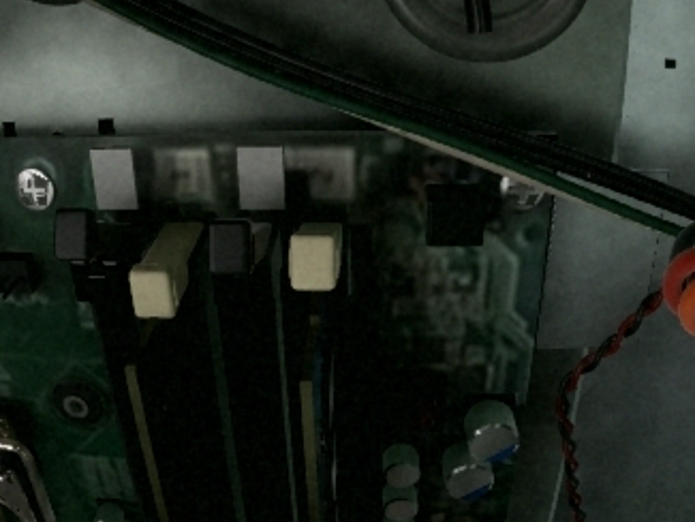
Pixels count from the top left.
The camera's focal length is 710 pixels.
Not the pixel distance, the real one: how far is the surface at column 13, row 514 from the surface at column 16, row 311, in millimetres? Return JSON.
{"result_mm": 48}

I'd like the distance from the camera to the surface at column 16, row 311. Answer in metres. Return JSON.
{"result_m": 0.111}

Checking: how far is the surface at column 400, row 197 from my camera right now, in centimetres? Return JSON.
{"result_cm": 10.1}

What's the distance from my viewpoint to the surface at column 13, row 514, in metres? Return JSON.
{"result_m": 0.128}

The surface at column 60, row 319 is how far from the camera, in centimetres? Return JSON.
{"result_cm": 11.2}

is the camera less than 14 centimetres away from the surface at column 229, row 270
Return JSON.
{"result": true}

